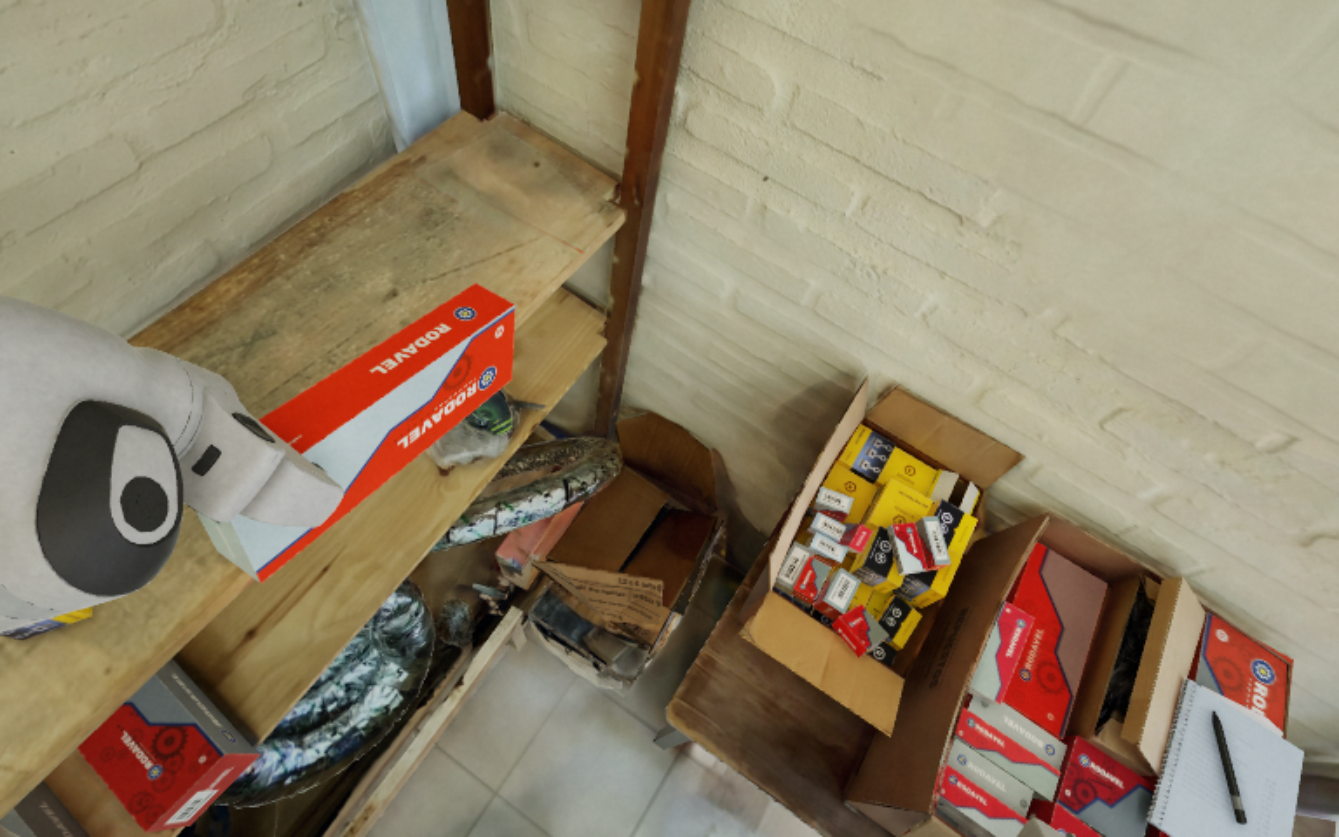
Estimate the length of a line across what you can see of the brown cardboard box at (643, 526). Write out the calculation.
Actual size ≈ 61.4 cm
Edge pixels: (565, 662), (695, 438)
Apparent size = √((695 - 565)² + (662 - 438)²) = 259 px
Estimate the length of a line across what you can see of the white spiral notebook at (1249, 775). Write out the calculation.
Actual size ≈ 18.0 cm
Edge pixels: (1164, 753), (1298, 789)
Apparent size = √((1298 - 1164)² + (789 - 753)²) = 139 px
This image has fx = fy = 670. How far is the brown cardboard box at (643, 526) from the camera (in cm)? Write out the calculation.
Distance = focal length × actual size / apparent size = 670 × 61.4 / 259 = 158.8 cm
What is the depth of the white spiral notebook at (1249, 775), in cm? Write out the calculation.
Distance = focal length × actual size / apparent size = 670 × 18.0 / 139 = 86.8 cm
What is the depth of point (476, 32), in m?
0.940
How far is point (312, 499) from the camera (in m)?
0.515
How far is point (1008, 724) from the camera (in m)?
0.918
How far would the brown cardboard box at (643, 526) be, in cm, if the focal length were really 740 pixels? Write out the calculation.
Distance = focal length × actual size / apparent size = 740 × 61.4 / 259 = 175.4 cm
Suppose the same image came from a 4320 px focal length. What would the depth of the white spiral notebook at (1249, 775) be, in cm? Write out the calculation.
Distance = focal length × actual size / apparent size = 4320 × 18.0 / 139 = 559.4 cm
